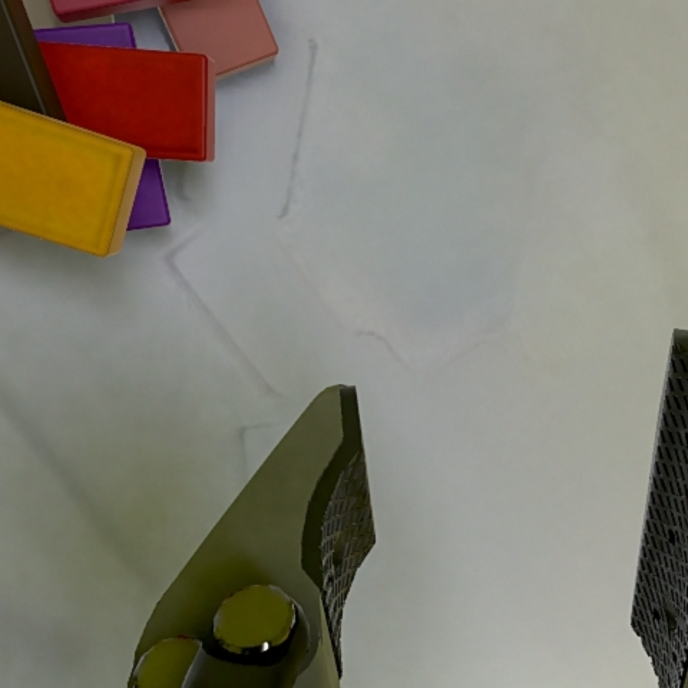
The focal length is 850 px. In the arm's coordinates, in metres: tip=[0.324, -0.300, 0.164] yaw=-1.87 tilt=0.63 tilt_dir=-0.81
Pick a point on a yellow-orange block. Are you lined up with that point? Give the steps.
Yellow-orange block: pixel (22, 178)
Where the gripper would land if lowered straight down: (338, 298)
Offset right in the image ≈ -0.087 m
Offset up in the image ≈ 0.039 m
Image right, in the arm's axes = (cos(yaw), sin(yaw)) = (cos(-1.87), sin(-1.87)) = (-0.295, -0.956)
Image up, in the arm's axes = (-sin(yaw), cos(yaw)) = (0.956, -0.295)
Move = offset right · image right + offset up · image up = -0.087 · (-0.295, -0.956) + 0.039 · (0.956, -0.295) = (0.063, 0.072) m
Goal = tip + move = (0.324, -0.300) + (0.063, 0.072) = (0.387, -0.228) m
Distance to move = √(0.063² + 0.072²) = 0.096 m
Lined up (within 0.02 m)? 0.096 ≥ 0.02, so no
